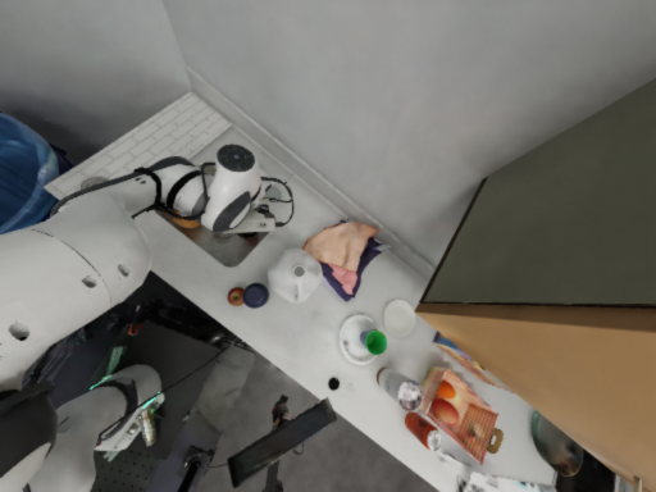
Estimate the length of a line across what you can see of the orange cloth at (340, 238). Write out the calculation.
Real span ~ 17.1 cm
Opposite edges: (332, 263), (346, 223)
Span in pixels = sqrt((346 - 332)**2 + (263 - 223)**2) = 42 px
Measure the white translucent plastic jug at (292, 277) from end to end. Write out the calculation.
Real span ~ 16.2 cm
Opposite edges: (278, 295), (311, 255)
Span in pixels = sqrt((311 - 278)**2 + (295 - 255)**2) = 52 px
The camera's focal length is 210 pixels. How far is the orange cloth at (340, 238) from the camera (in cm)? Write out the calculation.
Depth = focal length * real span / span in pixels = 210 * 17.1 / 42 = 85.5 cm
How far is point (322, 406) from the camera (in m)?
0.36
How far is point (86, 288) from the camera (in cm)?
20.6
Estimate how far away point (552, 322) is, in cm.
17.9
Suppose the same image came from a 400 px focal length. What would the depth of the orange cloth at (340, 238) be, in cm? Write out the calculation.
Depth = focal length * real span / span in pixels = 400 * 17.1 / 42 = 162.9 cm
